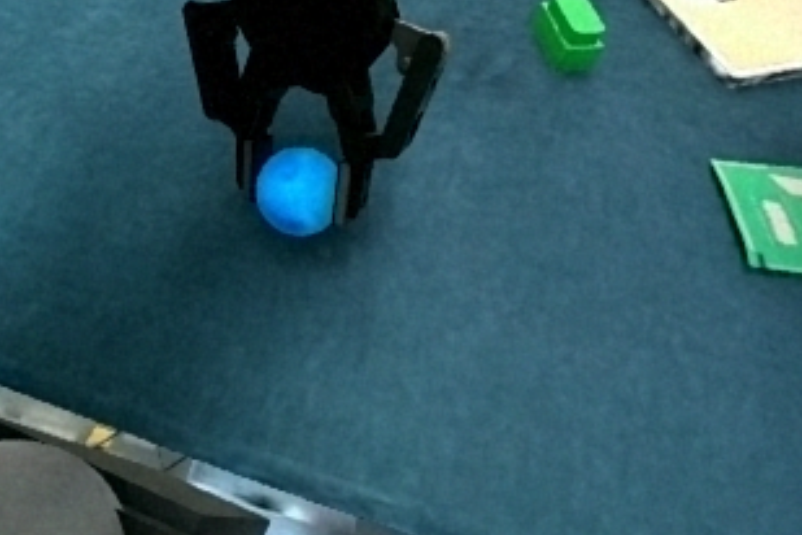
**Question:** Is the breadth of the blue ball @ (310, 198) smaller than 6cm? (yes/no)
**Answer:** yes

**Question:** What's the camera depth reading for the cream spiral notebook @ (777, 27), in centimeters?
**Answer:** 42.1

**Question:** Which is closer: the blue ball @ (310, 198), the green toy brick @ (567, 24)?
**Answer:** blue ball

